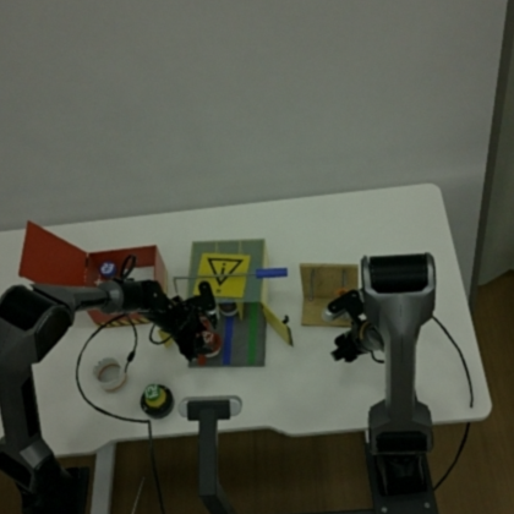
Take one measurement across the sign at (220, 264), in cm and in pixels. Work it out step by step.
Real span ≈ 11.0 cm
Endpoints: (199, 264), (249, 264)
Apparent span = 249 - 199 = 50 px
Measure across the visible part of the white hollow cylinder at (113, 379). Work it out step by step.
Real span ≈ 7.8 cm
Endpoints: (100, 360), (121, 391)
Apparent span = √((121 - 100)² + (391 - 360)²) = 37 px
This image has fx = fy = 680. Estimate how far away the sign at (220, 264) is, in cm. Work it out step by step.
Distance = focal length × real span / apparent span = 680 × 11.0 / 50 = 149.6 cm
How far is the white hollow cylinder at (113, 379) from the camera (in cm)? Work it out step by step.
Distance = focal length × real span / apparent span = 680 × 7.8 / 37 = 143.4 cm
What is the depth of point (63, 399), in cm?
144.5
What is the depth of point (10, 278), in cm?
164.2
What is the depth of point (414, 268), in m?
0.896
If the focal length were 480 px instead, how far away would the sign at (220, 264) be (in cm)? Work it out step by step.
Distance = focal length × real span / apparent span = 480 × 11.0 / 50 = 105.6 cm
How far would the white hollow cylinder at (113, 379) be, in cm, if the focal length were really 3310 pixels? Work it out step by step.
Distance = focal length × real span / apparent span = 3310 × 7.8 / 37 = 697.8 cm
